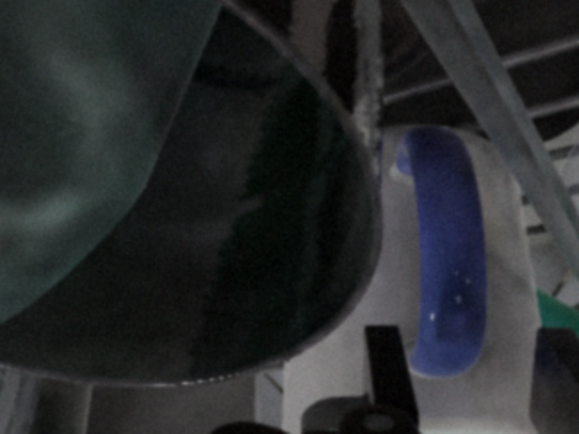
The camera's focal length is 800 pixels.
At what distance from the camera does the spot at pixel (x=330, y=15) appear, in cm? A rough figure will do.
about 7 centimetres
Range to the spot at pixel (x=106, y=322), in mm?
about 112 millimetres
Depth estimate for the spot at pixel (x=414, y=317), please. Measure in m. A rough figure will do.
about 0.21 metres
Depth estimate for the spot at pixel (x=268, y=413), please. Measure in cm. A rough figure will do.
about 56 centimetres
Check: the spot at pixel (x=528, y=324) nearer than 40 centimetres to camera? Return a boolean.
true
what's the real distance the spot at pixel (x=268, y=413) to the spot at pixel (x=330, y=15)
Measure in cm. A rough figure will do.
about 51 centimetres
